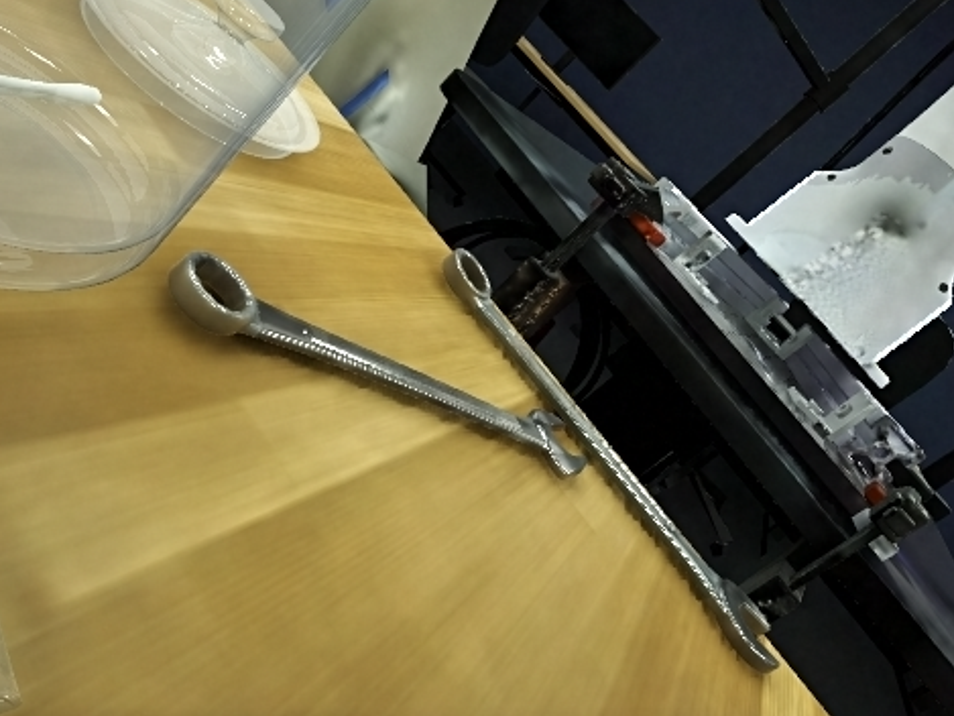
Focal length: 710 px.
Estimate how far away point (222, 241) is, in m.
0.197
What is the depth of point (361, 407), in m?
0.191
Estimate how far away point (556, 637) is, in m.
0.184
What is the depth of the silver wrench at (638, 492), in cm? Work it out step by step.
Real size ≈ 20.0 cm
Endpoints: (451, 254), (777, 669)
Size in the image = sqrt((777 - 451)^2 + (669 - 254)^2) = 528 px
Depth = focal length * real size / size in the image = 710 * 20.0 / 528 = 26.9 cm
